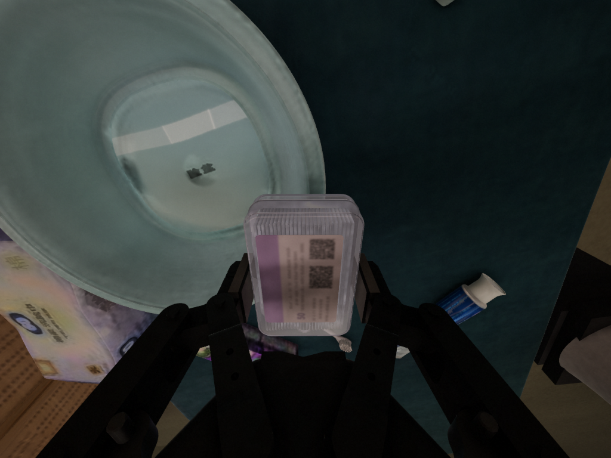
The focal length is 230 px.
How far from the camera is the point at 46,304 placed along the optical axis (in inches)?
8.96

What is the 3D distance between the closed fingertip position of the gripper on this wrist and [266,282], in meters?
0.029

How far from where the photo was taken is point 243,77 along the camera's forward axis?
0.184 meters

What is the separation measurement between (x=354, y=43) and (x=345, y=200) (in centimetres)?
15.6

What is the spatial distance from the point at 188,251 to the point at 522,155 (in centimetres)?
37.7

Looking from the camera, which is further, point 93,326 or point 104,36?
point 93,326

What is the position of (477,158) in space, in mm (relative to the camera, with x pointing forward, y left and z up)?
(234, -176, 72)

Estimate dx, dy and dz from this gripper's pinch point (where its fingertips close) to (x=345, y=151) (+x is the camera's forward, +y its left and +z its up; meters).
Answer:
(0.084, -0.041, 0.103)

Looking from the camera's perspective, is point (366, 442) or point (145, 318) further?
point (145, 318)

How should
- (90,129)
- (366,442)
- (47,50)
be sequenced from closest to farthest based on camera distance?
(366,442) → (47,50) → (90,129)

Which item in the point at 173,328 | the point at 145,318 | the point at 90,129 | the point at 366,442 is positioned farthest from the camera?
the point at 145,318

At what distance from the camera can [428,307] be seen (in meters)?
0.101

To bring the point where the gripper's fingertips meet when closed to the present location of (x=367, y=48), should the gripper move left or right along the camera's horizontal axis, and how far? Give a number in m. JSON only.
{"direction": "right", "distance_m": 0.053}

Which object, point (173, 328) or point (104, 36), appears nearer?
point (173, 328)

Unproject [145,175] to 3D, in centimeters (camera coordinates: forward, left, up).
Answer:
(24.0, 16.9, 5.7)

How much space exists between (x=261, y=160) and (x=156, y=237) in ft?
0.511

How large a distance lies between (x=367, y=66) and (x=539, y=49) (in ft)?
0.467

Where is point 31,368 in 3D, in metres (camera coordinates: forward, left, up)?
(0.722, 0.866, -0.443)

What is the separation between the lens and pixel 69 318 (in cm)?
23.7

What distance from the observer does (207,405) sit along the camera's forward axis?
0.070 metres

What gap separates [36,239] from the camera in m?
0.190

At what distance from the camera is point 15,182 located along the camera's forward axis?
0.180m

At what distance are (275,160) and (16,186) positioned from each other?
20.8 cm

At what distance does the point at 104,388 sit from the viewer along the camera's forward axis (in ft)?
0.237

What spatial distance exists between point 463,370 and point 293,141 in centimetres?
15.4

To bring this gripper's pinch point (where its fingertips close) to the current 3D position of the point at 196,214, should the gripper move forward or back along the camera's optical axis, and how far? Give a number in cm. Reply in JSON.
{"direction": "forward", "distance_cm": 11.5}

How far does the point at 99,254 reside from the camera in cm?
22.3
